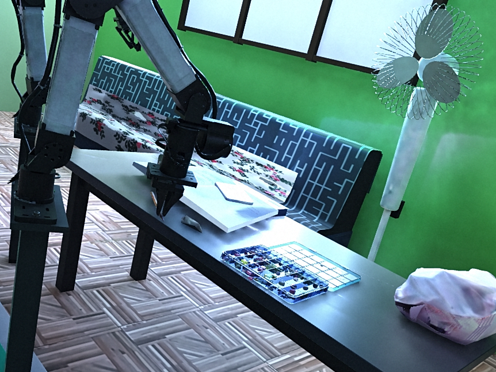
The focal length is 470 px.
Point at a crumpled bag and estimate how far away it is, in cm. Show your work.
Position in the image: (458, 310)
Endpoints: (454, 341), (456, 270)
Size in the image = √((456 - 454)² + (341 - 270)²) = 71 px
True size ≈ 12.9 cm
Depth = focal length · true size / size in the image = 470 · 12.9 / 71 = 85.4 cm
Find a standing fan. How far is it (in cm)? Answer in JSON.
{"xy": [439, 80], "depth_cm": 166.3}
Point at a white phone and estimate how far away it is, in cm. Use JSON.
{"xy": [229, 190], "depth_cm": 120.5}
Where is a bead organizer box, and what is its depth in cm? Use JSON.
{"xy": [275, 261], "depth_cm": 92.5}
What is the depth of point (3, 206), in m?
1.948
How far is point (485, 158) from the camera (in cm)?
179.1
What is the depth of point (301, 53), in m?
2.320
